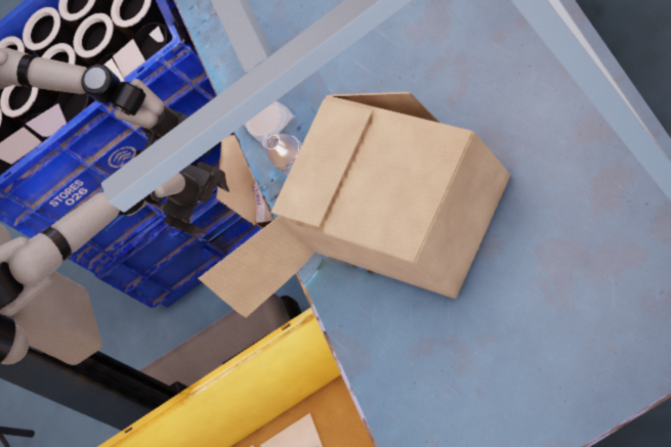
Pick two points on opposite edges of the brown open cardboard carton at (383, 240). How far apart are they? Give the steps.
Actual size ≈ 38.3 cm
Opposite edges: (288, 174), (458, 293)
Size in pixels = √((458 - 288)² + (293 - 174)²) = 208 px
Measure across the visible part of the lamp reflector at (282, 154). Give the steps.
Actual size ≈ 6.6 cm
Opposite edges: (282, 134), (282, 167)
Size in pixels = 167 - 134 = 33 px
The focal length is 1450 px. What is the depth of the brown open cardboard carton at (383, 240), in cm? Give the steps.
Distance = focal length × actual size / size in pixels = 1450 × 38.3 / 208 = 267.0 cm
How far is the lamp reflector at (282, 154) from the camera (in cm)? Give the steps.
Distance = focal length × actual size / size in pixels = 1450 × 6.6 / 33 = 290.0 cm
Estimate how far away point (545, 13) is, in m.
1.561
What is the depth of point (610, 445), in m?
3.223
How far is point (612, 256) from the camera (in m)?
2.499
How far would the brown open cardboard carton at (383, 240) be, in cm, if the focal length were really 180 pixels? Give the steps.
Distance = focal length × actual size / size in pixels = 180 × 38.3 / 208 = 33.1 cm
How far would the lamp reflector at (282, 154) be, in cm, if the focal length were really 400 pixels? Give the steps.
Distance = focal length × actual size / size in pixels = 400 × 6.6 / 33 = 80.0 cm
